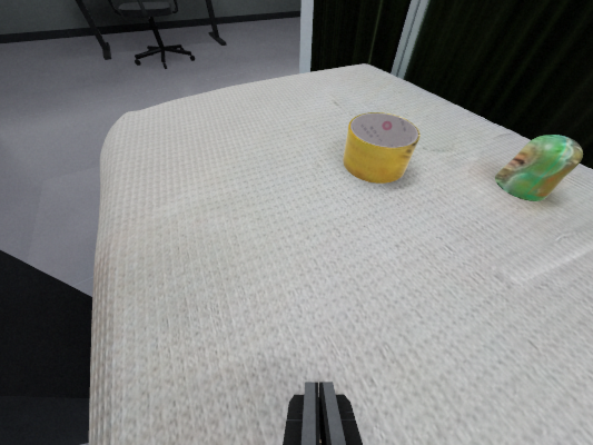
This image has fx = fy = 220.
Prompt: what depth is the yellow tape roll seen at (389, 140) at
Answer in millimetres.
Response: roughly 310 mm

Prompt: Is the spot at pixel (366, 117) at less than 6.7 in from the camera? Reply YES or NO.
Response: NO

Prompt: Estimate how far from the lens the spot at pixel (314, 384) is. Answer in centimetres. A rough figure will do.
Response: roughly 11 cm

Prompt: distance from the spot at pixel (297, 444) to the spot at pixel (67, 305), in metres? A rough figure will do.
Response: roughly 0.39 m

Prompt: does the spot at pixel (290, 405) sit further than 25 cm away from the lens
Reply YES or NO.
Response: NO

